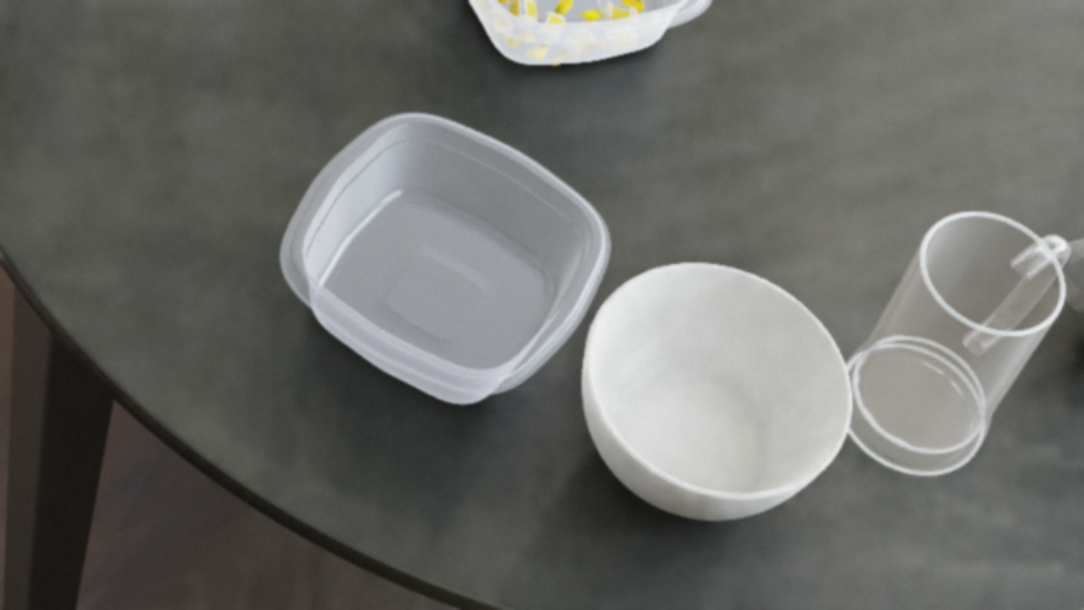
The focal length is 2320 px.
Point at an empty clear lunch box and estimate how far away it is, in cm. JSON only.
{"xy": [391, 274], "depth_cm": 143.2}
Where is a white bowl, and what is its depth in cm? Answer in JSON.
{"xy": [685, 366], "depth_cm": 142.5}
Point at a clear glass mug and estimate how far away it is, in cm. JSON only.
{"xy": [928, 386], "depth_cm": 136.0}
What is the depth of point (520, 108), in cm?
153.0
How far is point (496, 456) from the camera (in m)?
1.375
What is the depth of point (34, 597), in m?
1.818
